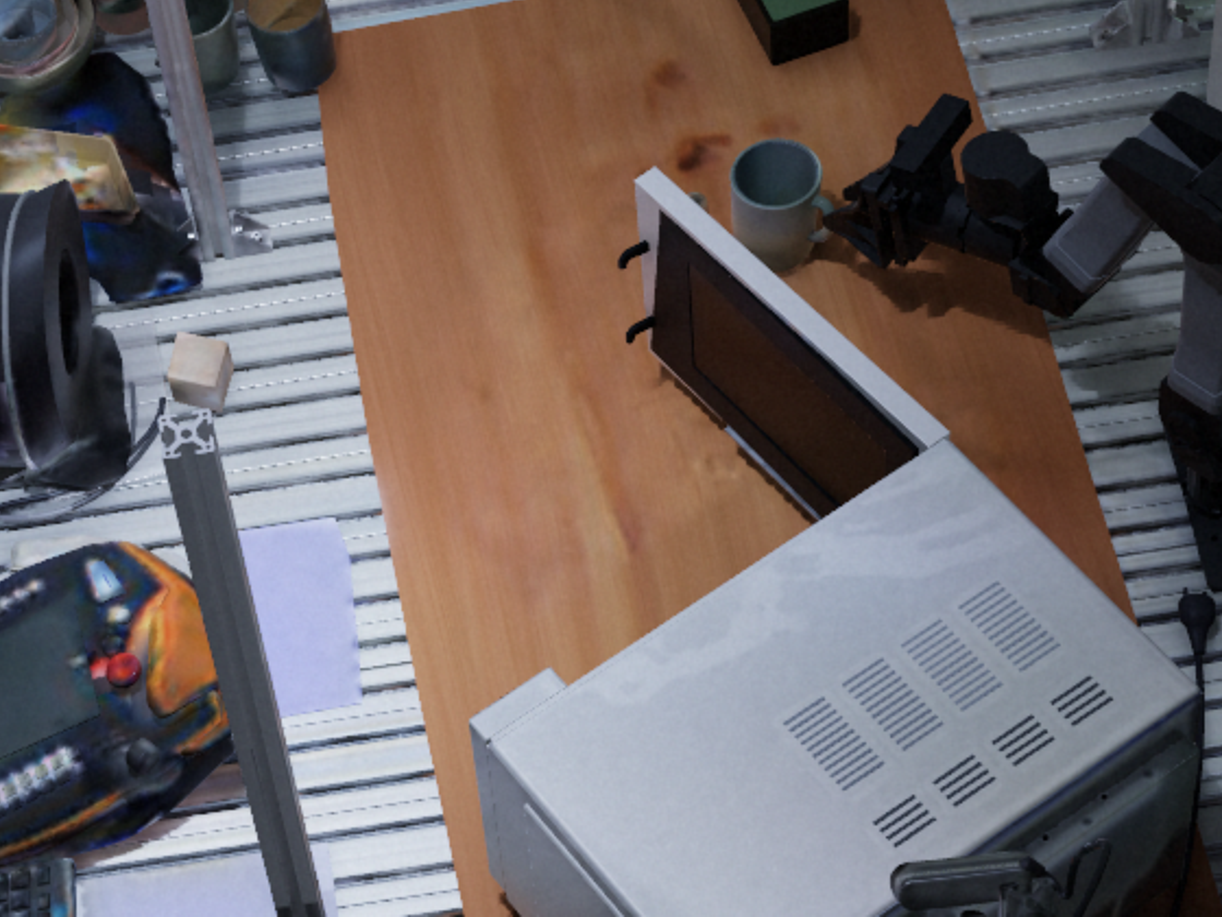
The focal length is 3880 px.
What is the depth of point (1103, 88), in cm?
356.4
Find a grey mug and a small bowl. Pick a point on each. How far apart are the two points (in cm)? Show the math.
Grey mug: at (758, 199), depth ≈ 348.9 cm
Small bowl: at (18, 33), depth ≈ 369.5 cm
Gap across the image ≈ 70.9 cm
Depth gap = 369.5 - 348.9 = 20.6 cm
Distance = sqrt(gap across the image^2 + depth gap^2) = sqrt(70.9^2 + 20.6^2) = 73.8 cm
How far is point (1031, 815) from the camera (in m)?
2.84
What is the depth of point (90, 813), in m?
3.15
